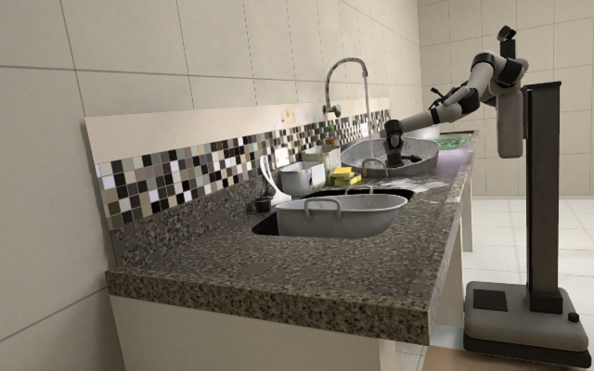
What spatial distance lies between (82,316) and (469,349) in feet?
5.435

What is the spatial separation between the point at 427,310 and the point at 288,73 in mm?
1249

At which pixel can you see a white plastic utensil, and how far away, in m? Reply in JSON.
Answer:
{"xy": [280, 196], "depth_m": 1.329}

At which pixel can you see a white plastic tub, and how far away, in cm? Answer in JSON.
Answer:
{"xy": [300, 173], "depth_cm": 137.1}

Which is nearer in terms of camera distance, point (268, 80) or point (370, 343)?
point (370, 343)

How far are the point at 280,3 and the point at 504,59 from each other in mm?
915

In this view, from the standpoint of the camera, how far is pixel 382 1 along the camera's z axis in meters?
3.004

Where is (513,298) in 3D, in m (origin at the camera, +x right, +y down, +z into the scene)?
(1.080, 0.562, 1.919)

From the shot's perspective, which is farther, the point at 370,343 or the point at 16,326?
the point at 16,326

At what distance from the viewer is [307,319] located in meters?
0.598

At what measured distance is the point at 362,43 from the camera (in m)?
2.501

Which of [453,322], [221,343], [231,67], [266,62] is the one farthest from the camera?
[453,322]

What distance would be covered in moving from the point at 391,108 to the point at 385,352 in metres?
2.819

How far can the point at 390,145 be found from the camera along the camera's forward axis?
1.528 metres

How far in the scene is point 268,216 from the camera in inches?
46.35

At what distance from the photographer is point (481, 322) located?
1.756 meters

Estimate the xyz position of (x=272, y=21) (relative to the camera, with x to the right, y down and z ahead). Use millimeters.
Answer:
(-94, -625, 1469)

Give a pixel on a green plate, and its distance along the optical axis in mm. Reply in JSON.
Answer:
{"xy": [454, 139], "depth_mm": 2064}

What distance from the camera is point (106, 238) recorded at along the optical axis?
0.822 metres

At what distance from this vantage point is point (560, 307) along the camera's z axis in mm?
1730
